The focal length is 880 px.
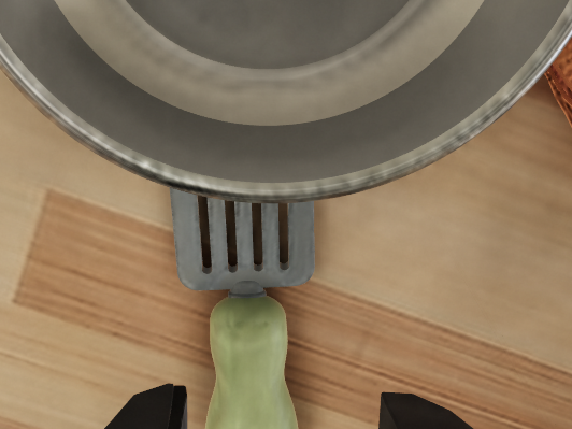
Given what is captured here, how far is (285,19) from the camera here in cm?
19.8

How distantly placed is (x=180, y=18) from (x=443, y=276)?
0.088 metres

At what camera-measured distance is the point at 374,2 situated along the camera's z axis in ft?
0.648

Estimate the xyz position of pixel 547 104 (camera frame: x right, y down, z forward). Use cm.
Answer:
(6.1, -2.5, 20.7)

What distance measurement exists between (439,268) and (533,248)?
0.92 inches

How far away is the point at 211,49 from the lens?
19.8 centimetres

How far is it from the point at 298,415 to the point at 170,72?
0.093 meters

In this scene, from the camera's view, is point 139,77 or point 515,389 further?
point 515,389

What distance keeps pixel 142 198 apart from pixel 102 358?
0.043m

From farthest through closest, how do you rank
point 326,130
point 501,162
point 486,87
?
point 501,162 > point 326,130 > point 486,87

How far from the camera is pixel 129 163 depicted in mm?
155

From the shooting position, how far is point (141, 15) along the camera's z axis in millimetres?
195

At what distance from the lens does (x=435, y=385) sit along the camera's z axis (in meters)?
0.225

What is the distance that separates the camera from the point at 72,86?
16.1 cm

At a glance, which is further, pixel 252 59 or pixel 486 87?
pixel 252 59

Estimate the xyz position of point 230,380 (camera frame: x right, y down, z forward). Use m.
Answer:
(-0.013, 0.039, 0.207)

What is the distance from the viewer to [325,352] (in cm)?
22.1

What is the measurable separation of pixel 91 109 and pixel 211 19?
0.048 meters

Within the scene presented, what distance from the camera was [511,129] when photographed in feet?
0.683

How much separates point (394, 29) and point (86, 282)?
9.4 cm

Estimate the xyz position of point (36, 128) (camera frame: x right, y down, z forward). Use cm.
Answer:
(-5.8, -2.0, 20.3)

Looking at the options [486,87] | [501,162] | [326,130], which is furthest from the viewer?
[501,162]

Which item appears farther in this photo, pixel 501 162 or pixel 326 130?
pixel 501 162
